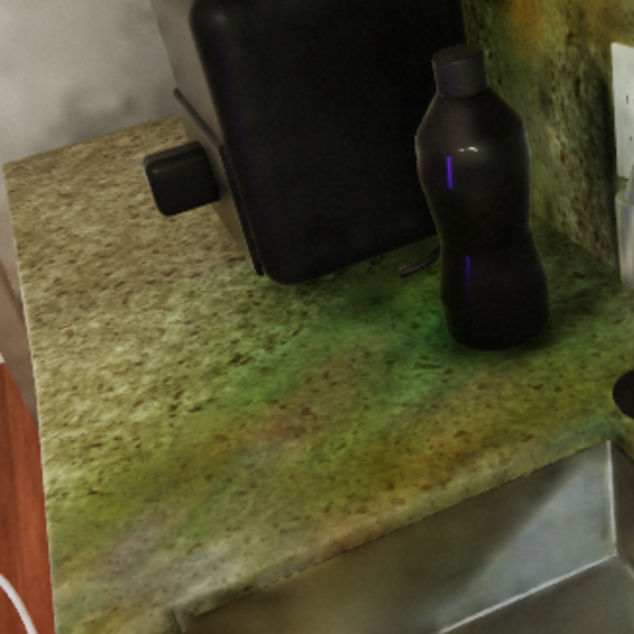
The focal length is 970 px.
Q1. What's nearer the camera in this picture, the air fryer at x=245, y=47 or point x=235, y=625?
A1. Point x=235, y=625

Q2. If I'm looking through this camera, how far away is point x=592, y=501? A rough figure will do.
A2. 33 inches

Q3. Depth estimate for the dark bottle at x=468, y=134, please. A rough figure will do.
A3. 33 inches

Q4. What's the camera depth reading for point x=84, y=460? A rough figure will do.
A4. 37 inches

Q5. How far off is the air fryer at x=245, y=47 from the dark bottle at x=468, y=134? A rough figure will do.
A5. 10 inches

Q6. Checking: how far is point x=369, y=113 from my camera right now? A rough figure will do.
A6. 41 inches

